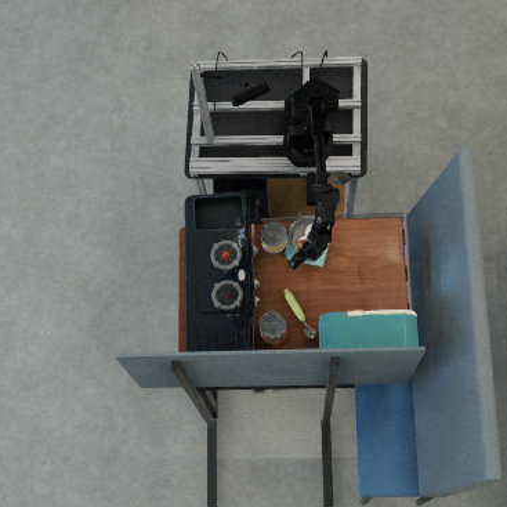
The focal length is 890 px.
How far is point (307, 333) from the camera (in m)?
2.279
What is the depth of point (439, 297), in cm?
223.0
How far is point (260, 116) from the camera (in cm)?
250.4
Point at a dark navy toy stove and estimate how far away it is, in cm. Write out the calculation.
Pixel: (230, 249)
Edges: (185, 272), (252, 271)
Size in pixels = √((252 − 185)² + (272 − 271)²) = 67 px
True size ≈ 17.5 cm
Depth = focal length × true size ÷ size in pixels = 890 × 17.5 ÷ 67 = 232.5 cm
